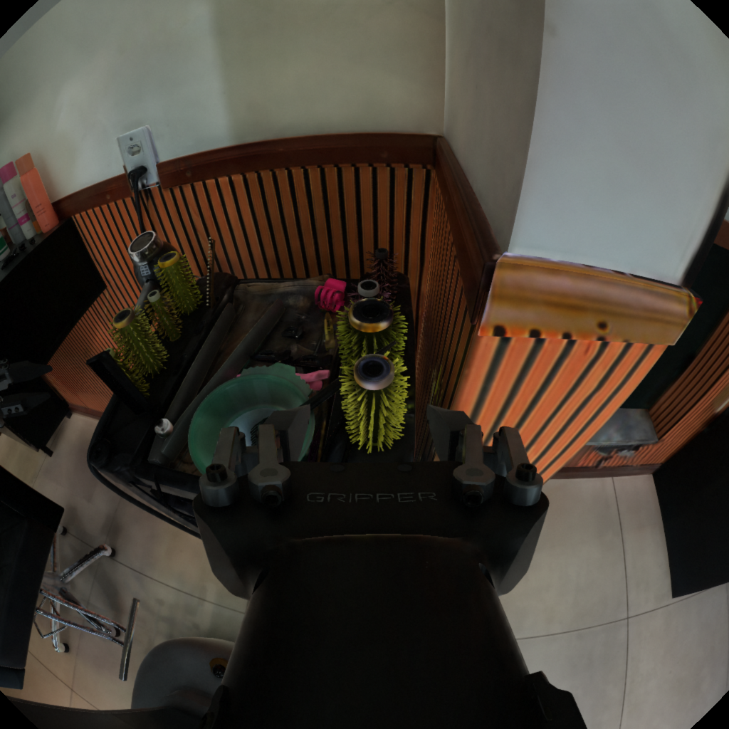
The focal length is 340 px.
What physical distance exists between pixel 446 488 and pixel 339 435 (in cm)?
24.9

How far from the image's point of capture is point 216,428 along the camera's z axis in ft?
1.09

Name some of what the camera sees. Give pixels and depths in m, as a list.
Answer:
- orange bottle (49, 219): 0.465 m
- green round brush (372, 368): 0.254 m
- salon chair (35, 542): 0.501 m

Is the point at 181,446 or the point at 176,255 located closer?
the point at 181,446

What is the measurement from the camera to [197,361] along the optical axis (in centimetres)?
39.6

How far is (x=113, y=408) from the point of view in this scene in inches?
13.76

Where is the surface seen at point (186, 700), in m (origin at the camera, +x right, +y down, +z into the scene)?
(-0.419, 0.794, 0.425)

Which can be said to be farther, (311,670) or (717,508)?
(717,508)

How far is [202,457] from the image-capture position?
11.37 inches

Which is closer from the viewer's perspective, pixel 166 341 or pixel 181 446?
pixel 181 446

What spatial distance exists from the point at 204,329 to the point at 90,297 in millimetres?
486

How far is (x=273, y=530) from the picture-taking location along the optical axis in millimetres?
66

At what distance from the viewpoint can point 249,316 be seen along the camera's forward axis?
49.1cm

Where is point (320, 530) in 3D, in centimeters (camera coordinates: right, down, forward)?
(-1.0, 3.6, 6.7)

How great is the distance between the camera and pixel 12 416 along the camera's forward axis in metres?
0.21

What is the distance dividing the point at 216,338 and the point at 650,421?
142.7 cm

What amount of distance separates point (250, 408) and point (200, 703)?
2.600 feet

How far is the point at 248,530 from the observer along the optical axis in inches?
2.58
